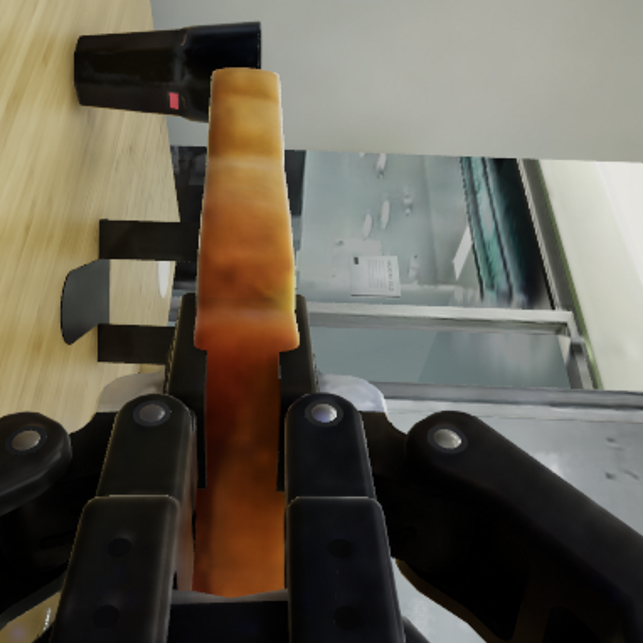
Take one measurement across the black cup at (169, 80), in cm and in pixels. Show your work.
Physical span ≈ 6.0 cm
Edges: (165, 30), (172, 115)
Apparent span = sqrt((172 - 165)^2 + (115 - 30)^2) = 85 px
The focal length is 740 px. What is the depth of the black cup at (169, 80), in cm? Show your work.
Distance from the camera = focal length * physical span / apparent span = 740 * 6.0 / 85 = 52.2 cm
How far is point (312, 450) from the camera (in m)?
0.108
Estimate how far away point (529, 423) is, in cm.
114.5
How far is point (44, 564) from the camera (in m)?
0.114
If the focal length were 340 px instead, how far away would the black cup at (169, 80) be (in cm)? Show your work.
Distance from the camera = focal length * physical span / apparent span = 340 * 6.0 / 85 = 24.0 cm
